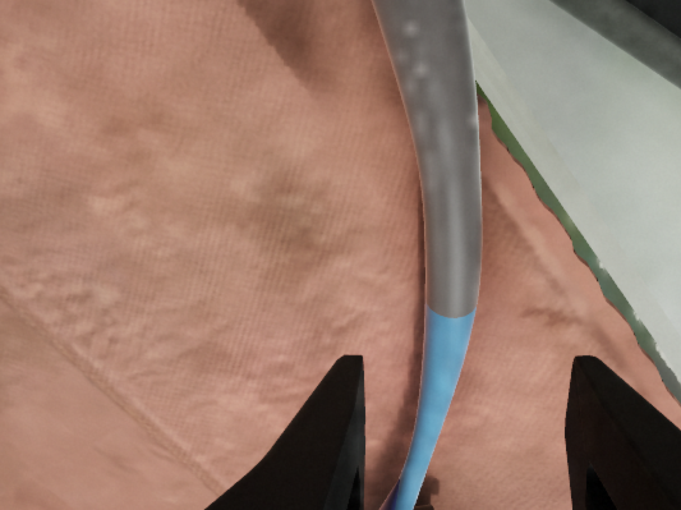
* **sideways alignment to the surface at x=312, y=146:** 0.9 inches to the left
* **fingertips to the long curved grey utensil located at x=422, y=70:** 1.7 inches
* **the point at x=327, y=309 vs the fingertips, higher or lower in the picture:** higher
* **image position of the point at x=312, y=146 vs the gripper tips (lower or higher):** higher
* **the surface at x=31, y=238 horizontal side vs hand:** left
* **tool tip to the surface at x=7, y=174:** 3.2 inches
